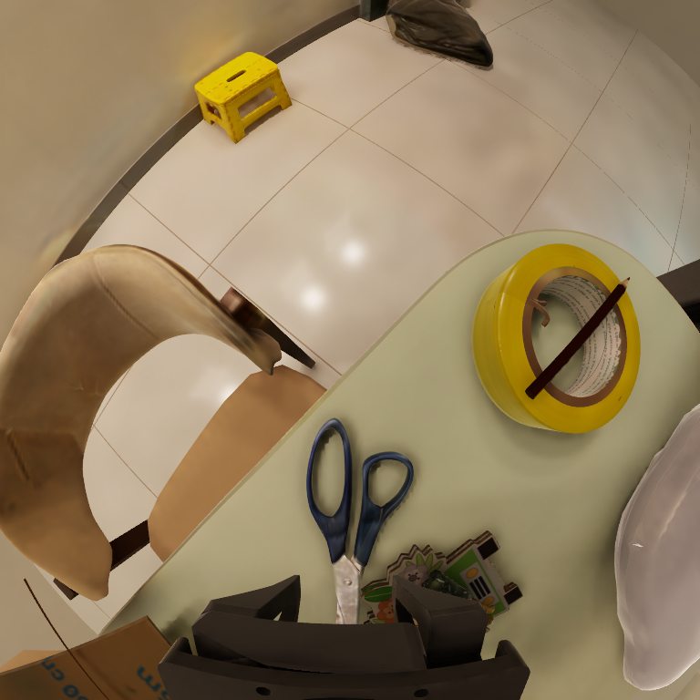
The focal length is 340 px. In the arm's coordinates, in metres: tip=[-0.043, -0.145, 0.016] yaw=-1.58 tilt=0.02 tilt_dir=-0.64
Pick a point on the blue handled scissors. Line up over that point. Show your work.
Blue handled scissors: pixel (375, 515)
Where the gripper would land: (346, 549)
Gap right in the picture ≈ 0.018 m
Gap up in the picture ≈ 0.027 m
Picture right, in the arm's axes = (cos(yaw), sin(yaw)) = (cos(-1.58), sin(-1.58)) = (-0.009, -1.000)
Picture up, in the arm's axes = (-sin(yaw), cos(yaw)) = (1.000, -0.009)
Move = gap right · picture right + gap up · picture up = 0.018 · (-0.009, -1.000) + 0.027 · (1.000, -0.009) = (0.027, -0.018) m
Target = tip + move = (-0.043, -0.145) + (0.027, -0.018) = (-0.016, -0.163) m
Length of the move = √(0.027² + (-0.018)²) = 0.032 m
Lined up before moving (within 0.02 m)? 0.032 ≥ 0.02, so no
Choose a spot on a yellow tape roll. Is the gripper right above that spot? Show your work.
Yellow tape roll: pixel (499, 356)
Where the gripper would land: (346, 549)
Gap right in the picture ≈ 0.083 m
Gap up in the picture ≈ 0.123 m
Picture right, in the arm's axes = (cos(yaw), sin(yaw)) = (cos(-1.58), sin(-1.58)) = (-0.009, -1.000)
Picture up, in the arm's axes = (-sin(yaw), cos(yaw)) = (1.000, -0.009)
Move = gap right · picture right + gap up · picture up = 0.083 · (-0.009, -1.000) + 0.123 · (1.000, -0.009) = (0.122, -0.084) m
Target = tip + move = (-0.043, -0.145) + (0.122, -0.084) = (0.079, -0.229) m
Length of the move = √(0.122² + (-0.084)²) = 0.148 m
Lined up (within 0.02 m)? 0.148 ≥ 0.02, so no
